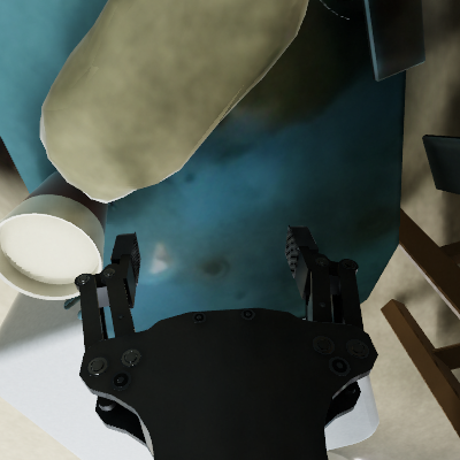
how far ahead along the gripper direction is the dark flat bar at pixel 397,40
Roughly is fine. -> It's 7cm.
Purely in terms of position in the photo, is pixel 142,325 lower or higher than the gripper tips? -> Pixel 142,325 is lower in the photo.
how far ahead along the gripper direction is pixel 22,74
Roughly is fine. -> It's 10cm.
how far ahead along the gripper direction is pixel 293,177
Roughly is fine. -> It's 10cm.
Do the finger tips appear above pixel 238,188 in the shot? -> No.
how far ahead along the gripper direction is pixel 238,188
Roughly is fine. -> It's 10cm.
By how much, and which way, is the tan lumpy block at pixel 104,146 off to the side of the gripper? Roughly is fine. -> Looks like 5cm to the left.
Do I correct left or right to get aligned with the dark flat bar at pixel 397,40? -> Should be right.
